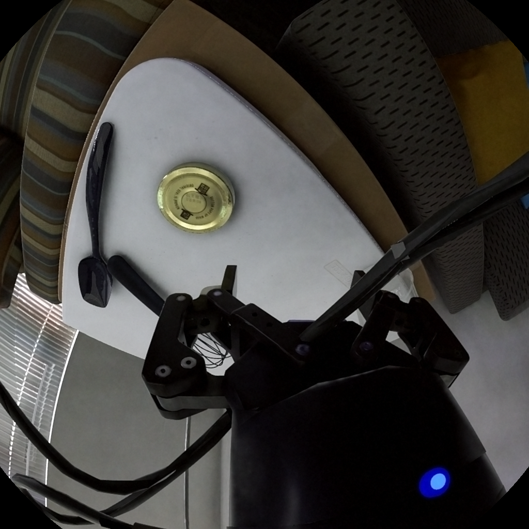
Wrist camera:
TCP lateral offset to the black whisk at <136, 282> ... 17 cm to the left
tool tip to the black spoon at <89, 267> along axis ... 7 cm
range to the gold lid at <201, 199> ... 17 cm
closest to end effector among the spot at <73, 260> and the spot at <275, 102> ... The spot at <275, 102>
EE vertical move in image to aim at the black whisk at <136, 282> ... Down
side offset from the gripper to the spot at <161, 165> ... 10 cm to the left
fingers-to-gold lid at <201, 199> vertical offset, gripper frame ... 5 cm up
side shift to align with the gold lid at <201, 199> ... 7 cm to the left
